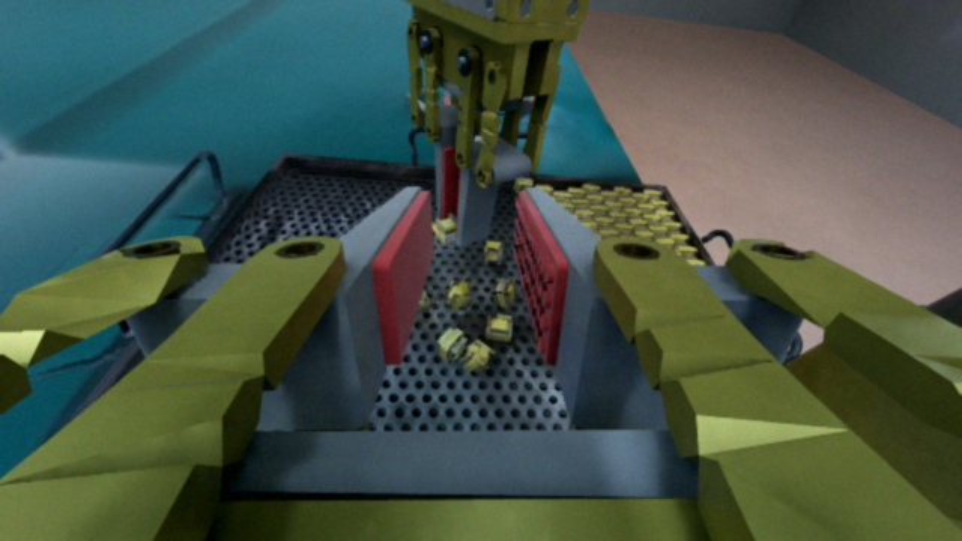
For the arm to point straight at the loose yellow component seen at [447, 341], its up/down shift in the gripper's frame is 0.103 m down.
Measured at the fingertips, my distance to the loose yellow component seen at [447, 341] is 0.130 m.
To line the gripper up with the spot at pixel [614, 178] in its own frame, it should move 0.165 m to the right and 0.042 m down.
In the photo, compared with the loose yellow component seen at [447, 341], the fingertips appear higher.
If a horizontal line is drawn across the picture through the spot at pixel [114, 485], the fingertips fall above it.
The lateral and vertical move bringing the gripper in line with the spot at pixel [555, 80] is 0.036 m to the right and 0.045 m up.
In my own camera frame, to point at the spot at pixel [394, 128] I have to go up.
